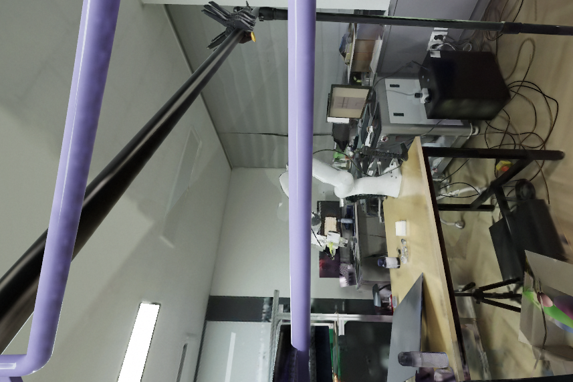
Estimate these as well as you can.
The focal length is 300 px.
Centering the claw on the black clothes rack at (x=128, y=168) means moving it 14.0 centimetres left and 3.4 centimetres up.
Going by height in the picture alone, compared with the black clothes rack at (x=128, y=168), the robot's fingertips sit lower.
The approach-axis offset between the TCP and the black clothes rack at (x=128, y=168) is 13.2 centimetres.
